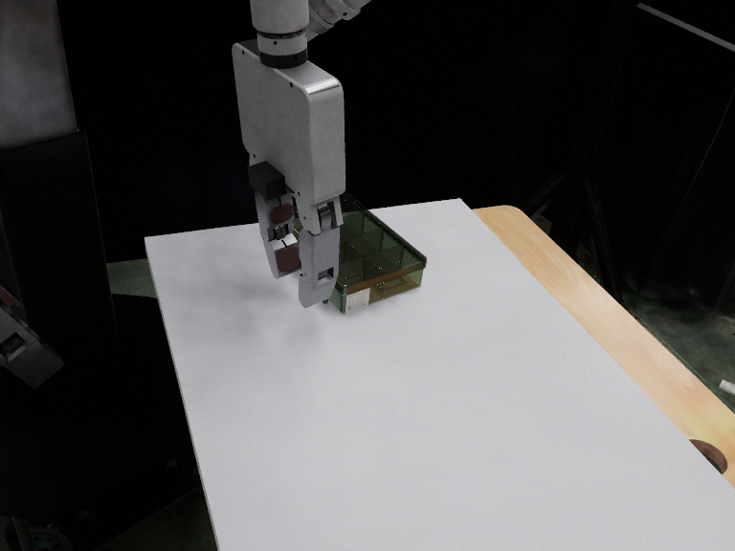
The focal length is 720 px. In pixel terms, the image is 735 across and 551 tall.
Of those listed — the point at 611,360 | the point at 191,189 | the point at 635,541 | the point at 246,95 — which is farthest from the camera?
the point at 191,189

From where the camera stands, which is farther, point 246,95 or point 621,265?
point 621,265

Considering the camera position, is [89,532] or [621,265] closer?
[89,532]

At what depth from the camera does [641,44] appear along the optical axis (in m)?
1.876

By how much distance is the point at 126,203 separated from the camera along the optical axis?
1997mm

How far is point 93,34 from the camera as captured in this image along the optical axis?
164.7 cm

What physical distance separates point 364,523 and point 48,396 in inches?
31.86

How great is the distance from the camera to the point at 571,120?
220.6 cm

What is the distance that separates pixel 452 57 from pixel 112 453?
1.327 m

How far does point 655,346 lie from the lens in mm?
933

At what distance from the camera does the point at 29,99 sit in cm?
99.1

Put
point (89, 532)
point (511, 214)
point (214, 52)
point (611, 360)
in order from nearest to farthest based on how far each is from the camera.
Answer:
point (611, 360) < point (511, 214) < point (89, 532) < point (214, 52)

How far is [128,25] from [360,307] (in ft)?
3.549

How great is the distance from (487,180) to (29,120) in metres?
1.465

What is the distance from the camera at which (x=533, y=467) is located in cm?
72.6

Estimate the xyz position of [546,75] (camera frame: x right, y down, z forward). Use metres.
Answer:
(0.523, -0.585, 2.106)

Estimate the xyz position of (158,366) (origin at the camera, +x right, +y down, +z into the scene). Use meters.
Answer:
(-0.410, 0.179, 1.417)

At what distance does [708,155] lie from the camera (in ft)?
5.977

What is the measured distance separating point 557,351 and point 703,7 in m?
1.244

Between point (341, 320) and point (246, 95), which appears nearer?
point (246, 95)

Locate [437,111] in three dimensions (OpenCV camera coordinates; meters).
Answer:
(0.198, -0.463, 2.036)

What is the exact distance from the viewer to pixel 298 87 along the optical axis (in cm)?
66.3

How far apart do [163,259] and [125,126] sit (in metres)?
0.977
